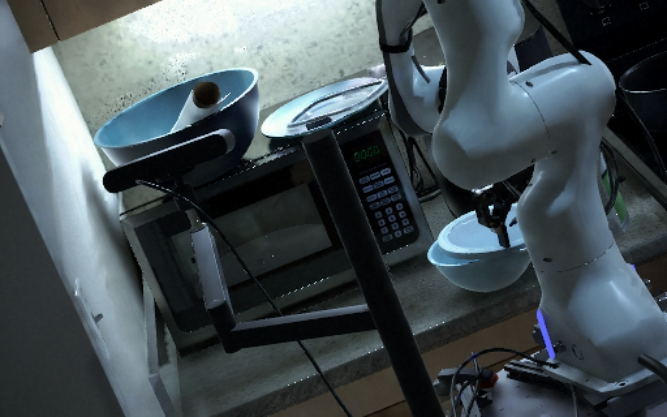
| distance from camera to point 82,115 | 3.36 m |
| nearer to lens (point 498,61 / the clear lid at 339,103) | point 498,61 |
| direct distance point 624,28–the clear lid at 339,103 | 0.54 m |
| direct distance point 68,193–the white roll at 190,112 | 0.26 m |
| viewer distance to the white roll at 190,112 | 2.95 m |
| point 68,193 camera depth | 2.81 m |
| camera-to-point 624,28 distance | 3.28 m |
